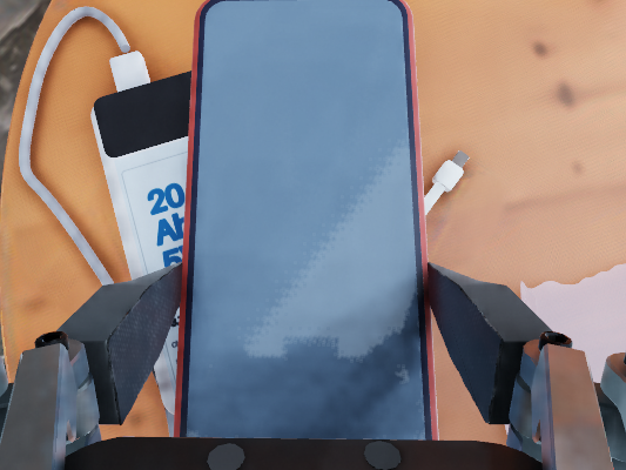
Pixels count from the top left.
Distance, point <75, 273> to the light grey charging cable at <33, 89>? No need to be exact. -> around 10 cm
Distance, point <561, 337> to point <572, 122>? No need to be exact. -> around 20 cm
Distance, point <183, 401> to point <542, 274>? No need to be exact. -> around 18 cm
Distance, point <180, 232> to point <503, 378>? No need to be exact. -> around 14 cm
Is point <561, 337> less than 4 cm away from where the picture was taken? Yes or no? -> no
